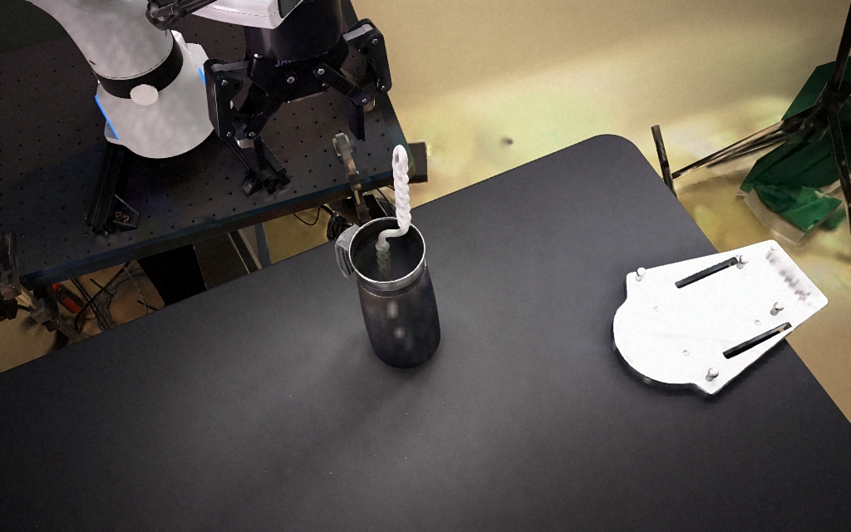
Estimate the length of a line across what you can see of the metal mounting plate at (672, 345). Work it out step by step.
Actual size ≈ 16.6 cm
Edge pixels: (670, 263), (750, 365)
Size in pixels = √((750 - 670)² + (365 - 263)²) = 130 px
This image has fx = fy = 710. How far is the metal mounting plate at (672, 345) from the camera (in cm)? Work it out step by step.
Depth = focal length · actual size / size in pixels = 710 · 16.6 / 130 = 90.7 cm
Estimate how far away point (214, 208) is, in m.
1.022
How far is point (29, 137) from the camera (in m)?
1.113
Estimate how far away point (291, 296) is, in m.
1.000
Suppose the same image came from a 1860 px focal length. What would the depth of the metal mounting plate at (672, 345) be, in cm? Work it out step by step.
Depth = focal length · actual size / size in pixels = 1860 · 16.6 / 130 = 237.5 cm
